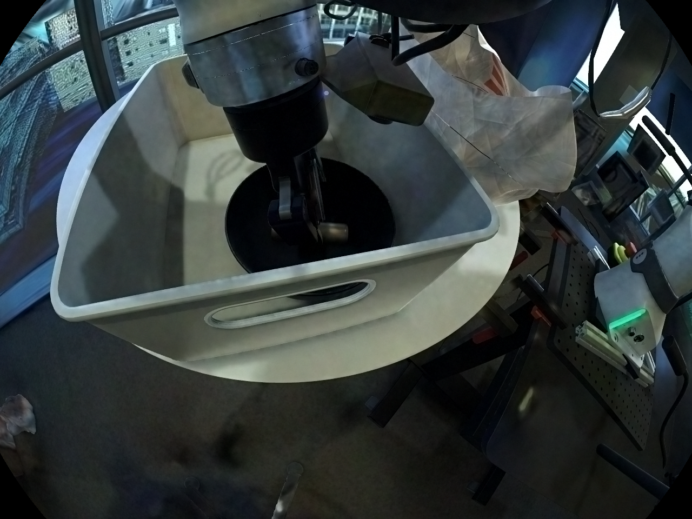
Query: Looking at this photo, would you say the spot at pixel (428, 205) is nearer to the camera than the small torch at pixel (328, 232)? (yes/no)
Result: yes
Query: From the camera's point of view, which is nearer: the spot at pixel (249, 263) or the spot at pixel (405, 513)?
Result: the spot at pixel (249, 263)
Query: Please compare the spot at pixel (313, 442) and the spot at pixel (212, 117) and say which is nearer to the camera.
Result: the spot at pixel (212, 117)
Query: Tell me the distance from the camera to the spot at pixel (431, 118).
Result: ~31.8 cm
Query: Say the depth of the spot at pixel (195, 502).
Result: ~52.6 cm
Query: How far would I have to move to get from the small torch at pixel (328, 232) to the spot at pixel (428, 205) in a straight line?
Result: ~11.9 cm
